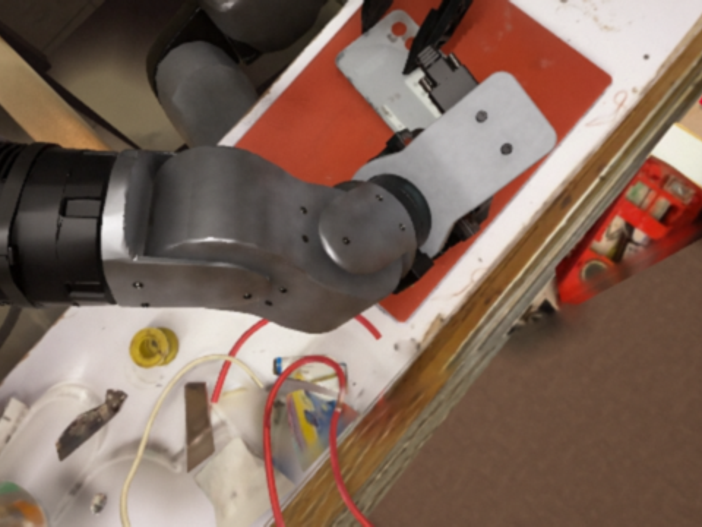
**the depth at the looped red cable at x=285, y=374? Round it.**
32 cm

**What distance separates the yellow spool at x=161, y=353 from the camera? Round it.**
34 cm

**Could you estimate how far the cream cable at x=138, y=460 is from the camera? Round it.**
30 cm

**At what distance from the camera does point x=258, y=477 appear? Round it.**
33 cm

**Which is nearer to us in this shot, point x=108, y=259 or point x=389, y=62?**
point x=108, y=259

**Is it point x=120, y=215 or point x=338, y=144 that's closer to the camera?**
point x=120, y=215

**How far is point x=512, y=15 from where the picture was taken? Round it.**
36 cm

